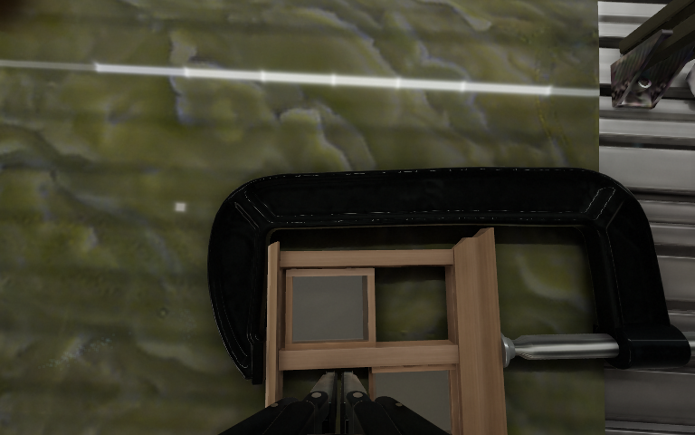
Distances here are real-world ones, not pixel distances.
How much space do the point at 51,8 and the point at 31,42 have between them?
3.2 cm

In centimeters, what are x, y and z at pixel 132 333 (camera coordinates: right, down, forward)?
(-15.4, 8.3, 20.7)

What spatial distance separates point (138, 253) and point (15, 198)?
4.14 inches

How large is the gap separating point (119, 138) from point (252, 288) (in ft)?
0.530

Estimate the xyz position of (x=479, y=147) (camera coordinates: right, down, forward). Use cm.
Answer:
(10.0, -5.3, 22.0)

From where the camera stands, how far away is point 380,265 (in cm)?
19.1

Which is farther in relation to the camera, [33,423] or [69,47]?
[69,47]

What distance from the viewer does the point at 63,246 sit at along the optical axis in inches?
8.44

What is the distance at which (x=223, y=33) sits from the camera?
232 millimetres

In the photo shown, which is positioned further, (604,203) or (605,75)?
(605,75)

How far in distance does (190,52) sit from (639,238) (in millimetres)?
355

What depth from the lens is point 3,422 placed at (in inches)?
7.92

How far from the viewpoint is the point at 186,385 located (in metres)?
0.203

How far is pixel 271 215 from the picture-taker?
0.644 feet

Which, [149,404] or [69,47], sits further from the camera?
[69,47]

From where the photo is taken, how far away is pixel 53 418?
201mm

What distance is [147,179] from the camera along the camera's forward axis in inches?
8.64
